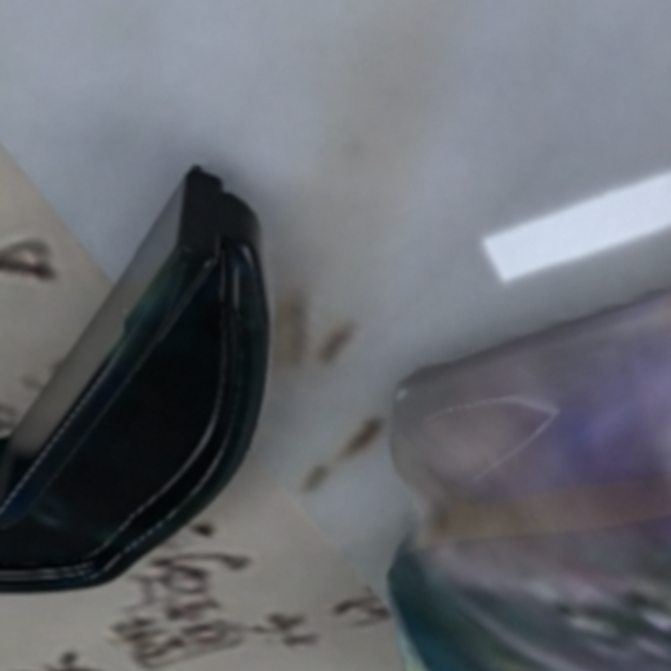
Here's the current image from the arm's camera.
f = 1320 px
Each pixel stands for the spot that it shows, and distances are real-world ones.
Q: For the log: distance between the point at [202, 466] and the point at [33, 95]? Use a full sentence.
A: The actual distance between the point at [202, 466] and the point at [33, 95] is close to 0.089 m.
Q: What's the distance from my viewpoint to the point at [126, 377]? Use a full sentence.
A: The camera is separated from the point at [126, 377] by 0.244 m.
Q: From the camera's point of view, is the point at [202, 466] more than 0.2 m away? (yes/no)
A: yes
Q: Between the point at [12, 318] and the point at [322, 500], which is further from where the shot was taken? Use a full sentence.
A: Ranking the point at [322, 500] and the point at [12, 318] by depth, the farther comes out as the point at [322, 500].
